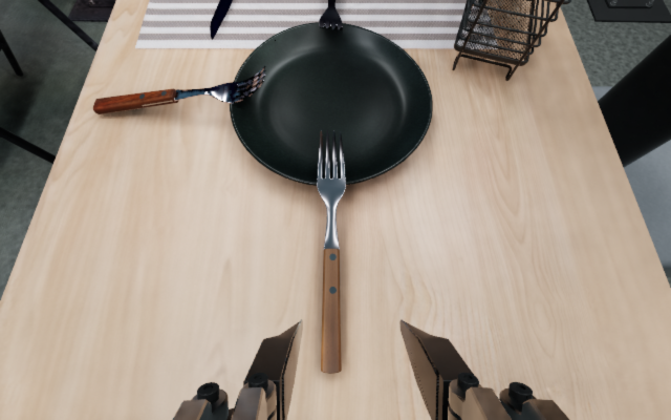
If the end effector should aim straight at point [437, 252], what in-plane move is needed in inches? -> The move is 3.5 inches right and 0.2 inches up.
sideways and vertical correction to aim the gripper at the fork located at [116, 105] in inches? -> Slide 9.6 inches left and 6.0 inches up.
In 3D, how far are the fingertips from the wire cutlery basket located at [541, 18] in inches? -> Roughly 13.3 inches.
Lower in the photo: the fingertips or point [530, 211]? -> The fingertips are lower in the photo.
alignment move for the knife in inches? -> Needs 6.1 inches left and 11.1 inches up to point at the knife.
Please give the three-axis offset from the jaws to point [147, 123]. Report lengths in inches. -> 8.5 inches left, 5.3 inches up and 8.2 inches forward from the fingertips.
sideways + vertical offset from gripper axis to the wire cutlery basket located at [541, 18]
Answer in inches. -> To center the wire cutlery basket located at [541, 18] on the tool axis, the gripper moves 7.4 inches right and 8.9 inches up.
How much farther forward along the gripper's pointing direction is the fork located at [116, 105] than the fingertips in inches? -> About 7.8 inches.
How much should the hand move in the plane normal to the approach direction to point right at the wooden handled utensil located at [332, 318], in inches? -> To center the wooden handled utensil located at [332, 318] on the tool axis, the gripper moves 0.4 inches left and 1.6 inches down.
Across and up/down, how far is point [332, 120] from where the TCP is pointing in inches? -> 0.4 inches left and 5.4 inches up, roughly.
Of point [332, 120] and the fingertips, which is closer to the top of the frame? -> Point [332, 120] is closer to the top edge than the fingertips.
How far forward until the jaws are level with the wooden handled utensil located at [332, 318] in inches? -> 3.8 inches in the pointing direction.
